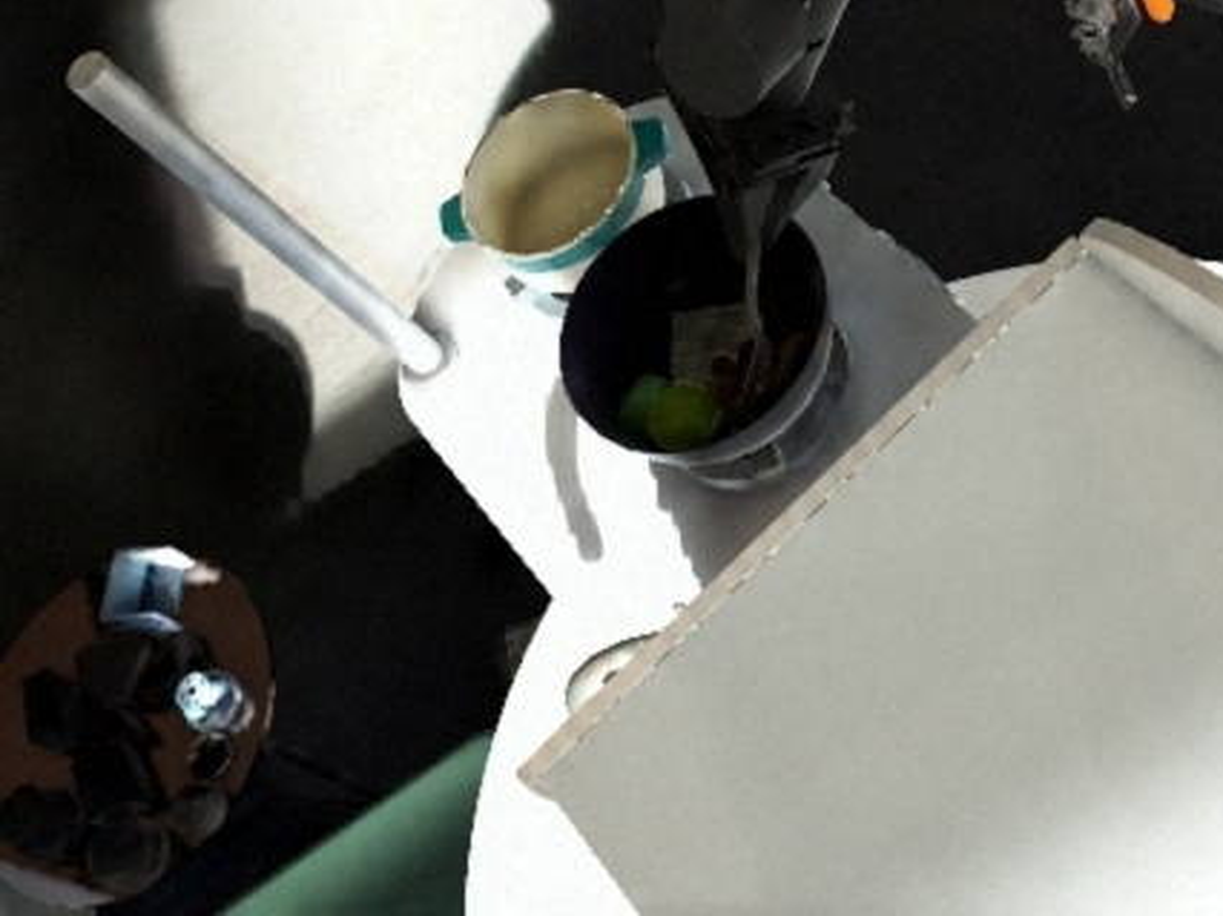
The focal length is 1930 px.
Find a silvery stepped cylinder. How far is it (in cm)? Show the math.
Pixel: (196, 699)
Edge pixels: (183, 712), (237, 685)
Size in the image = √((237 - 183)² + (712 - 685)²) = 60 px
Real size ≈ 6.8 cm
Depth = focal length × real size / size in the image = 1930 × 6.8 / 60 = 218.7 cm
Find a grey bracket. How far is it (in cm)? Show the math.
Pixel: (142, 598)
Edge pixels: (109, 579), (177, 594)
Size in the image = √((177 - 109)² + (594 - 579)²) = 70 px
Real size ≈ 8.4 cm
Depth = focal length × real size / size in the image = 1930 × 8.4 / 70 = 231.6 cm
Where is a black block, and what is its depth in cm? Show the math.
Pixel: (61, 716)
Edge pixels: (41, 669), (61, 749)
Size in the image = √((61 - 41)² + (749 - 669)²) = 82 px
Real size ≈ 10.2 cm
Depth = focal length × real size / size in the image = 1930 × 10.2 / 82 = 240.1 cm
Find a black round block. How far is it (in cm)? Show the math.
Pixel: (119, 862)
Edge pixels: (94, 835), (163, 869)
Size in the image = √((163 - 94)² + (869 - 835)²) = 77 px
Real size ≈ 9.1 cm
Depth = focal length × real size / size in the image = 1930 × 9.1 / 77 = 228.1 cm
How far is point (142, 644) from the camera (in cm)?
233.4
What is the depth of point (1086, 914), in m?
0.603
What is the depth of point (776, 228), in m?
1.068
